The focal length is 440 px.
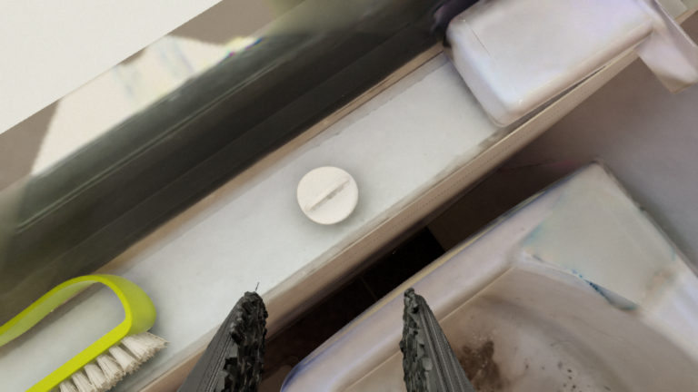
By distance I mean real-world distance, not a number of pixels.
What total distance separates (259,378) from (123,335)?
8.6cm

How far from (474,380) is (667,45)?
1.762 feet

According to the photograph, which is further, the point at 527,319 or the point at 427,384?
the point at 527,319

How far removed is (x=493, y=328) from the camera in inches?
24.79

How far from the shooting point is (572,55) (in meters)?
0.192

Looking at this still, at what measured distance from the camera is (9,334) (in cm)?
18.3

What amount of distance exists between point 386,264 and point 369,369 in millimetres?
909

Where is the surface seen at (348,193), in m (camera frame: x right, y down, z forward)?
(0.000, -0.001, 0.194)

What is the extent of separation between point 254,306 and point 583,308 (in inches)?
18.23

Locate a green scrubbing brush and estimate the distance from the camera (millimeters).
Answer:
(84, 368), 178 millimeters

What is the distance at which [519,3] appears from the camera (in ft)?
0.651

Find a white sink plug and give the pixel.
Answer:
[328,195]

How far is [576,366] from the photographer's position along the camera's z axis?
0.611 m

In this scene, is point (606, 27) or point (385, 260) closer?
point (606, 27)

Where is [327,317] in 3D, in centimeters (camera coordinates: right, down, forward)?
(-6.1, 34.7, 127.1)

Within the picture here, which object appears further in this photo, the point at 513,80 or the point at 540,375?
the point at 540,375

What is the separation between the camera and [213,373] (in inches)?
3.49

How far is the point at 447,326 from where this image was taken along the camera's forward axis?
2.043 feet

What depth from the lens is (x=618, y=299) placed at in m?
0.407
